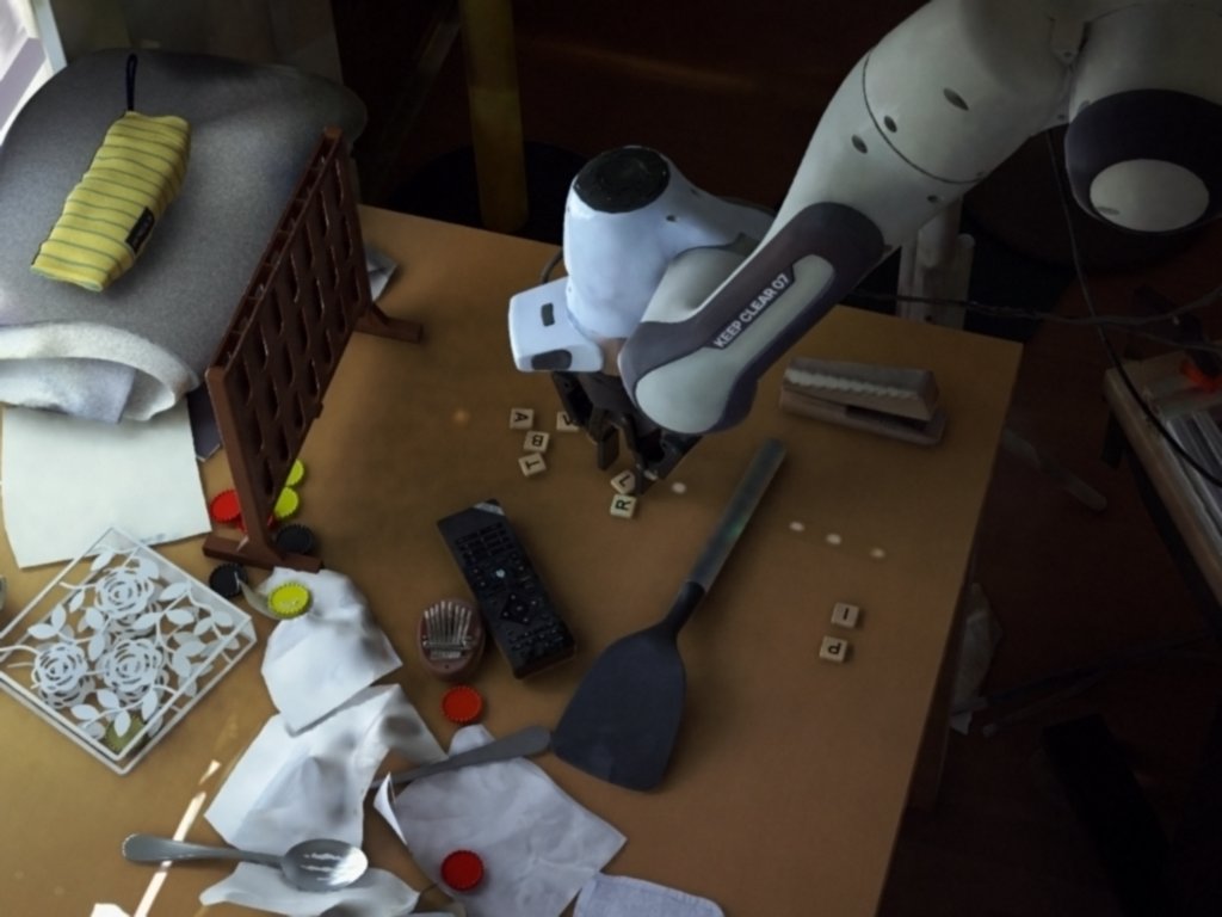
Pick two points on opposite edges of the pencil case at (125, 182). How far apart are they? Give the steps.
Physical span ~ 7.5 cm
Edges: (89, 165), (168, 203)
Span in the image = sqrt((168 - 89)**2 + (203 - 165)**2) = 88 px
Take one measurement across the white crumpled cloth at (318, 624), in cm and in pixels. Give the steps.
Physical span ~ 9.4 cm
Edges: (265, 655), (366, 598)
Span in the image = sqrt((366 - 265)**2 + (655 - 598)**2) = 116 px
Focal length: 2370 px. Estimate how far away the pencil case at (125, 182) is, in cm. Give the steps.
Distance = focal length * physical span / span in the image = 2370 * 7.5 / 88 = 202.0 cm
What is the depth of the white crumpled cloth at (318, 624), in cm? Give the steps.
Distance = focal length * physical span / span in the image = 2370 * 9.4 / 116 = 192.1 cm
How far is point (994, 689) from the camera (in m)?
2.704
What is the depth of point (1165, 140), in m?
1.356
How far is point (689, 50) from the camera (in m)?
3.344
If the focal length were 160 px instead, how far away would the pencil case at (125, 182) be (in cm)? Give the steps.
Distance = focal length * physical span / span in the image = 160 * 7.5 / 88 = 13.6 cm
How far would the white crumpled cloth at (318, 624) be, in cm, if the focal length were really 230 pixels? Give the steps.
Distance = focal length * physical span / span in the image = 230 * 9.4 / 116 = 18.6 cm
